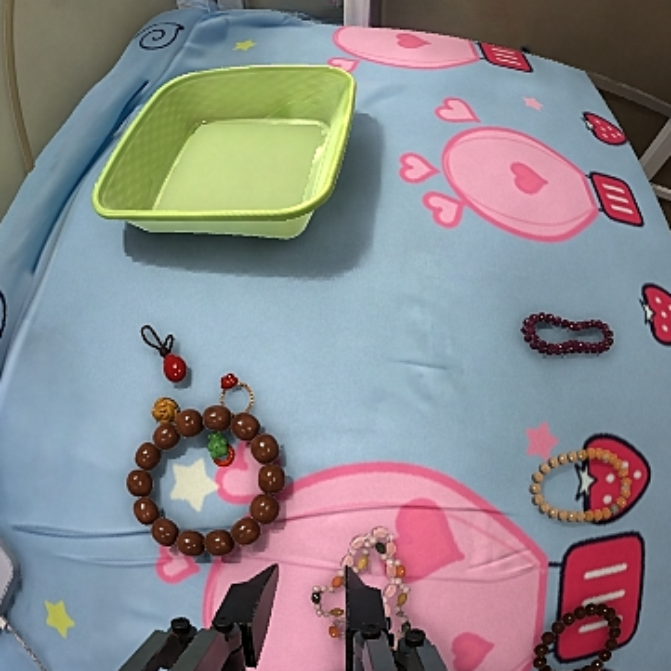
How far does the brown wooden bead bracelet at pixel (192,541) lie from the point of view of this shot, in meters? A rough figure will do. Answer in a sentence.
Along the camera's viewing axis, the brown wooden bead bracelet at pixel (192,541) is 0.20 meters out.
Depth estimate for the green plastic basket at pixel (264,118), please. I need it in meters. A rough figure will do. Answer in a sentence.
The z-distance from the camera to the green plastic basket at pixel (264,118) is 0.34 meters.
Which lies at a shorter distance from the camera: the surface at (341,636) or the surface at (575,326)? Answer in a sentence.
Between the surface at (341,636) and the surface at (575,326), the one more in the foreground is the surface at (341,636).
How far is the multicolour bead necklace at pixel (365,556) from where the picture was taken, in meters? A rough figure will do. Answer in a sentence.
The multicolour bead necklace at pixel (365,556) sits 0.20 meters from the camera.
